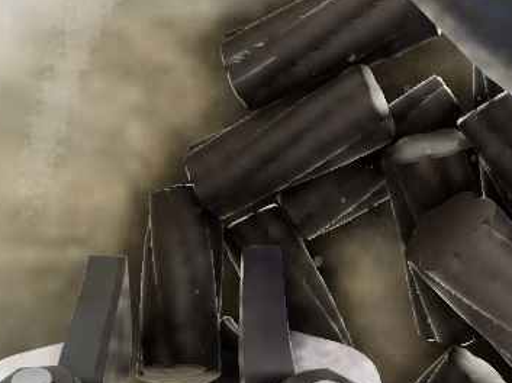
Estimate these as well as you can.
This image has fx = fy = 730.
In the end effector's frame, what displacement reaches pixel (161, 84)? 5 millimeters left; 34 millimeters up; 27 millimeters forward.
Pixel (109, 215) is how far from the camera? 153 millimeters.
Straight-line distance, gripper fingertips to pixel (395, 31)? 61 millimeters.
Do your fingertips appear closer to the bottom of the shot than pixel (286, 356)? No.
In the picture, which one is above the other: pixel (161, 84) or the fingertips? Pixel (161, 84).
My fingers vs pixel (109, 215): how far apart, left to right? 16 millimeters left.
